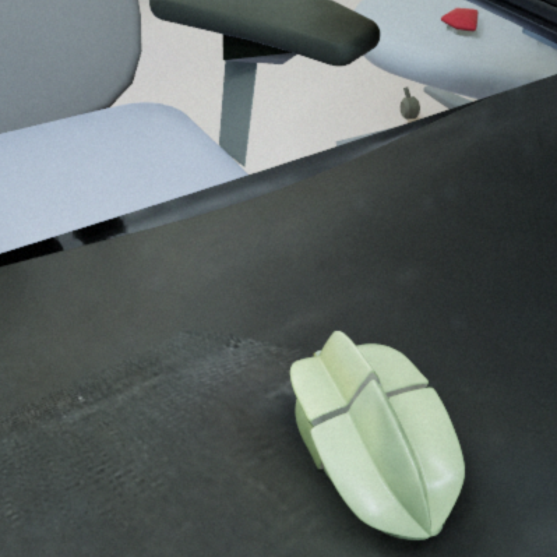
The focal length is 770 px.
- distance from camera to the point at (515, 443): 27.0cm
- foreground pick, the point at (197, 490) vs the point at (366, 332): the point at (197, 490)
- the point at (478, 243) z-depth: 36.7cm
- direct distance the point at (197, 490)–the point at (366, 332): 10.1cm
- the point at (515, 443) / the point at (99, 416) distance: 15.4cm
